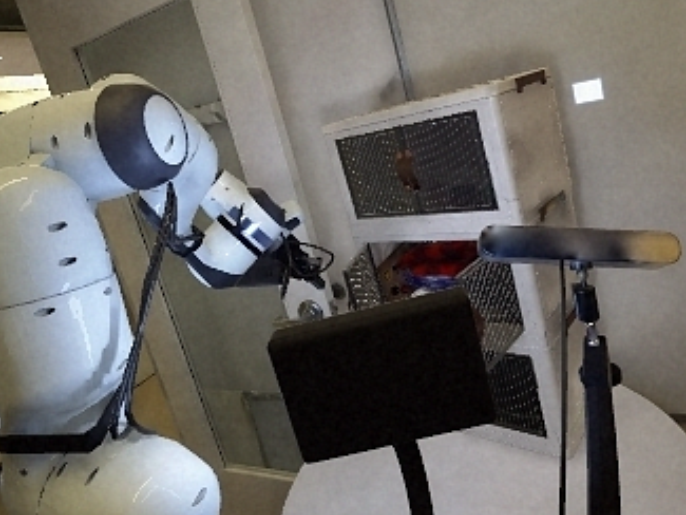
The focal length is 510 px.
Query: What distance separates the cabinet tier located at <518, 161> from the camera, in centimeters?
Result: 95
Query: What's the distance from my viewpoint to pixel <108, 349>, in centimeters?
Result: 45
Query: how far the cabinet tier located at <518, 161> from pixel <298, 408>
(in centimeters)
Result: 78
